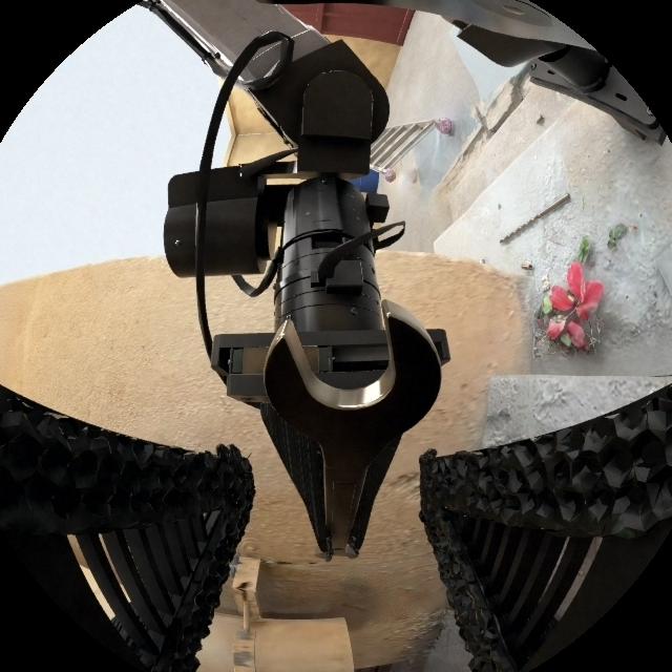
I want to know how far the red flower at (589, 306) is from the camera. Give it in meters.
0.24 meters.

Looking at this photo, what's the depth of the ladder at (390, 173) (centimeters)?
The camera is 136 centimeters from the ladder at (390, 173).

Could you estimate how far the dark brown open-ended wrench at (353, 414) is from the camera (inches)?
2 inches or so.

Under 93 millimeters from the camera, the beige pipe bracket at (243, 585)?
no

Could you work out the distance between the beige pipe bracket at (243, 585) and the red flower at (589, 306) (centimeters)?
Somewhere around 57 centimeters.

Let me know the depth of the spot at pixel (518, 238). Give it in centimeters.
Roughly 40 centimeters from the viewpoint.

